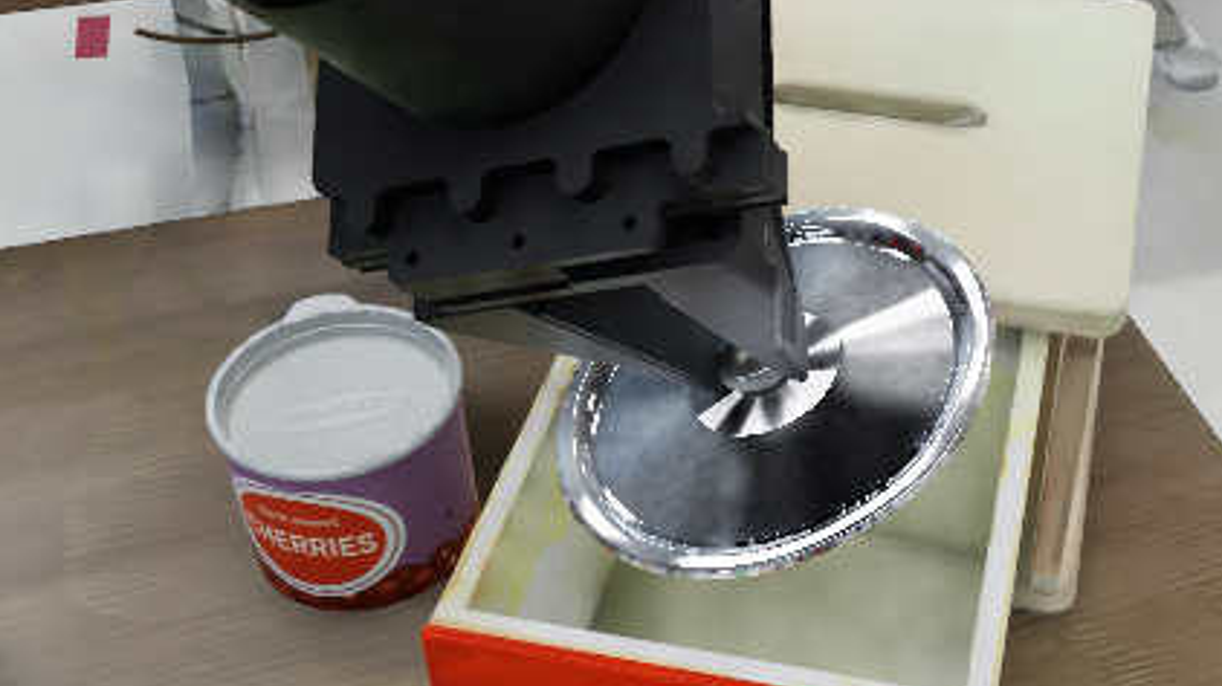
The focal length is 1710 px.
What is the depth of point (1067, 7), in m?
0.508
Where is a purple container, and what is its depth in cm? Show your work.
Location: (412, 502)
Edge pixels: (252, 543), (477, 490)
Apparent size = sqrt((477 - 252)^2 + (543 - 490)^2) = 231 px
Physical size ≈ 6.0 cm
Depth = focal length * physical size / apparent size = 1710 * 6.0 / 231 = 44.4 cm
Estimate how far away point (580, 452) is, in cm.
36.7
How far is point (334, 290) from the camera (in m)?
0.569
